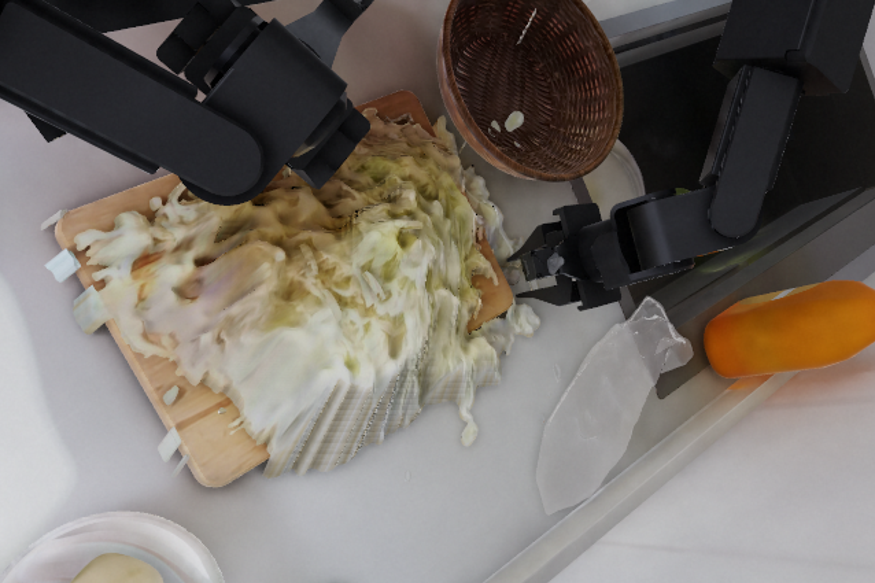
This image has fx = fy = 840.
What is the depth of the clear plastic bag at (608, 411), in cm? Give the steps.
Actual size ≈ 8.9 cm
Endpoints: (569, 384), (632, 429)
Apparent size = sqrt((632 - 569)^2 + (429 - 384)^2) = 77 px
Depth = focal length * actual size / apparent size = 840 * 8.9 / 77 = 97.1 cm
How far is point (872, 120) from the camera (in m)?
1.40
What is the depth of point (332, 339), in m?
0.67
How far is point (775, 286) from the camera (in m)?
1.16
